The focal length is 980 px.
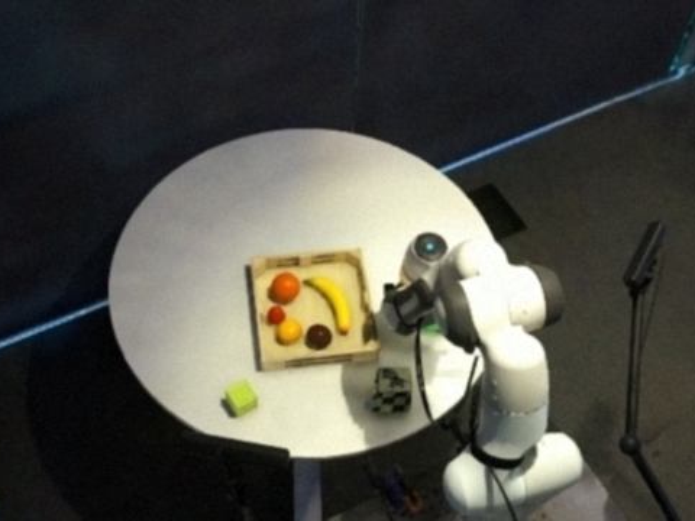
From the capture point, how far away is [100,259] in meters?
3.083

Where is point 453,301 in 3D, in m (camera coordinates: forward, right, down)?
(1.585, 0.173, 0.067)

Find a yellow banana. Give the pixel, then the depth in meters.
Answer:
[342,322], 2.361 meters

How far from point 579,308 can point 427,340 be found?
1140 millimetres

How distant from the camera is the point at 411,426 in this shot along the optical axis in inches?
88.50

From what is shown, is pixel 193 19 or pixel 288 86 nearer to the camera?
pixel 193 19

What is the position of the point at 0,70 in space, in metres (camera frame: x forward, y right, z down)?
(2.344, -0.837, -0.460)

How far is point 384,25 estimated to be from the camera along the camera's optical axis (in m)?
2.908

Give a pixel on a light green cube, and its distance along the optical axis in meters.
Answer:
[239,400], 2.206 meters

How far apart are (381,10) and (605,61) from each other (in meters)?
1.212

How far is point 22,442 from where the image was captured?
9.734ft

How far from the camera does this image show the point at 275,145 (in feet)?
8.949

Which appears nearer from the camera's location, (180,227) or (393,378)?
(393,378)

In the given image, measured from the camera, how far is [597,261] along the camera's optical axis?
347.3 cm

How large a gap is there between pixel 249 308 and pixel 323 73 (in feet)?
2.908

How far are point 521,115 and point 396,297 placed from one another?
1929mm

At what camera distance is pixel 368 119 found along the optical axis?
3219 mm

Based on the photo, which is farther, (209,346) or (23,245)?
(23,245)

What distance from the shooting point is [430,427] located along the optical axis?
120.71 inches
